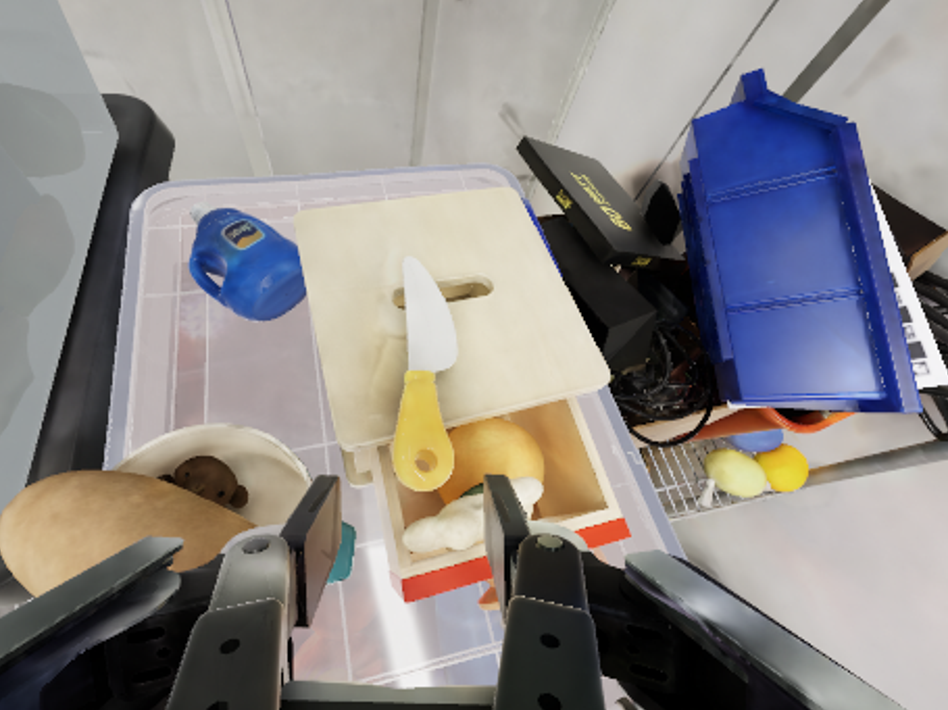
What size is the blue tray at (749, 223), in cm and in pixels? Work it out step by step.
Real size ~ 36.9 cm
Edge pixels: (741, 73), (820, 409)
Apparent size = sqrt((820 - 741)**2 + (409 - 73)**2) = 345 px
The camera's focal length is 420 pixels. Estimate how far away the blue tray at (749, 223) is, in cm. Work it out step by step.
Depth = focal length * real size / apparent size = 420 * 36.9 / 345 = 44.9 cm
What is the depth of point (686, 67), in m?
0.851
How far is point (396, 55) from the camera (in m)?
1.030
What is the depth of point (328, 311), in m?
0.224
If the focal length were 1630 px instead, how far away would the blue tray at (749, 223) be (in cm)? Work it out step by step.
Depth = focal length * real size / apparent size = 1630 * 36.9 / 345 = 174.3 cm
